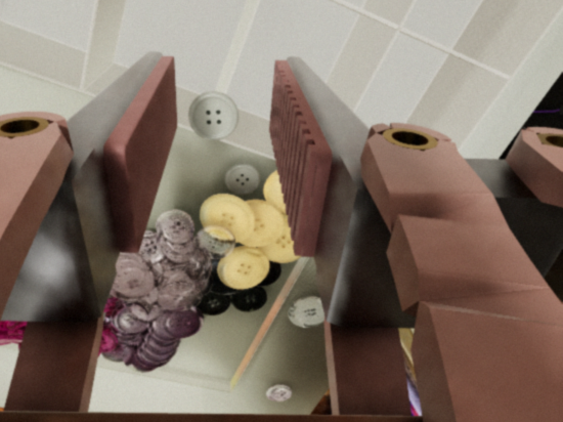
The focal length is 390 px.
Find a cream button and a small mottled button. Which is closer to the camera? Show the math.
Cream button: at (212, 209), depth: about 20.3 cm
Small mottled button: at (283, 394), depth: about 30.5 cm
Depths: 20.3 < 30.5
Closer to the camera: cream button
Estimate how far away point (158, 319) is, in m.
0.243
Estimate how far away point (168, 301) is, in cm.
23.1
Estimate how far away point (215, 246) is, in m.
0.209
